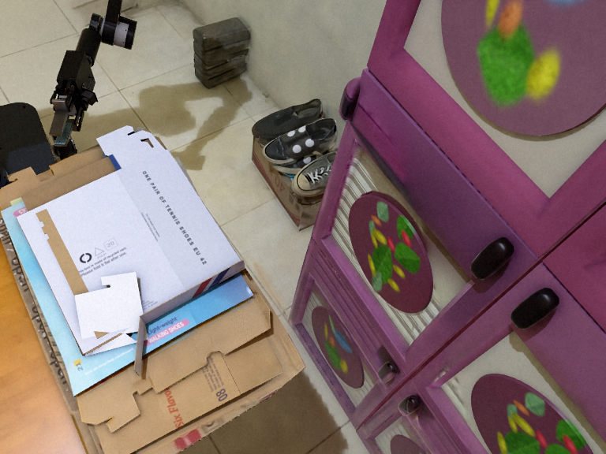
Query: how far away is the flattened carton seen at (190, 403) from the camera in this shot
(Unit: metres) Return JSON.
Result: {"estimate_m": 0.89}
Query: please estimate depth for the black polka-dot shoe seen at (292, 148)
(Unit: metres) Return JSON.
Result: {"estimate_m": 1.83}
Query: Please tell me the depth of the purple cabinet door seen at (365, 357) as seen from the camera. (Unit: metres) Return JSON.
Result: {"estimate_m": 1.33}
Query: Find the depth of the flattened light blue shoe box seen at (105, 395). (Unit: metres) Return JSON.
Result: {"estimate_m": 0.88}
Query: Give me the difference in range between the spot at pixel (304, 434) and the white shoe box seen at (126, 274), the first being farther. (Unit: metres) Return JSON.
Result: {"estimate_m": 0.66}
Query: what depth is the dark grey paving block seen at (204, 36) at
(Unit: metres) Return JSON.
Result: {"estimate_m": 2.13}
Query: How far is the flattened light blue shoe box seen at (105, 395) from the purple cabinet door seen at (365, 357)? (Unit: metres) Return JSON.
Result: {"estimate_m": 0.66}
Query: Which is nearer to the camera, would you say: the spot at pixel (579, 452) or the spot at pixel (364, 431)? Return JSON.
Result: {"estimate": "spot at pixel (579, 452)"}
